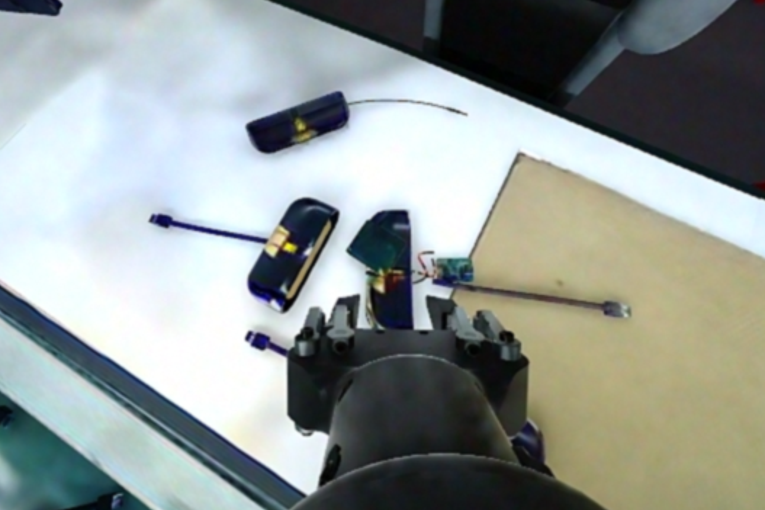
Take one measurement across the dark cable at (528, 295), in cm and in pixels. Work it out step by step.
Real size ≈ 15.6 cm
Endpoints: (432, 279), (631, 312)
Size in pixels = √((631 − 432)² + (312 − 279)²) = 202 px
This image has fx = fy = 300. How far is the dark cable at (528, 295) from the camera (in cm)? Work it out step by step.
Depth = focal length × real size ÷ size in pixels = 300 × 15.6 ÷ 202 = 23.2 cm
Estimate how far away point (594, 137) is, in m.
0.285
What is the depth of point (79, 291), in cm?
25.5
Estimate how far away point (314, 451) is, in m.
0.217
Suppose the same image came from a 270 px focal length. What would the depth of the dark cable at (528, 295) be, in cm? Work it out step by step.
Depth = focal length × real size ÷ size in pixels = 270 × 15.6 ÷ 202 = 20.9 cm
